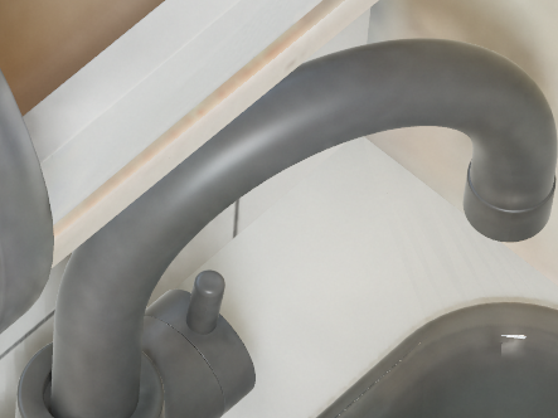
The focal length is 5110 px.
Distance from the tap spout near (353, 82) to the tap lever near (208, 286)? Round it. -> 9 centimetres
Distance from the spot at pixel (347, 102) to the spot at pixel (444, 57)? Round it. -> 3 centimetres
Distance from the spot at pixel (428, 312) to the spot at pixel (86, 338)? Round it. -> 14 centimetres
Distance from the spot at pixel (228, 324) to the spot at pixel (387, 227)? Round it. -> 8 centimetres
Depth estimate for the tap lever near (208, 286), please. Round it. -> 120 centimetres
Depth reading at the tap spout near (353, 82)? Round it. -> 113 centimetres
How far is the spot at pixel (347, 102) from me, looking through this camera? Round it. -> 113 centimetres
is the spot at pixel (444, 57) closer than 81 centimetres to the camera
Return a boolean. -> false
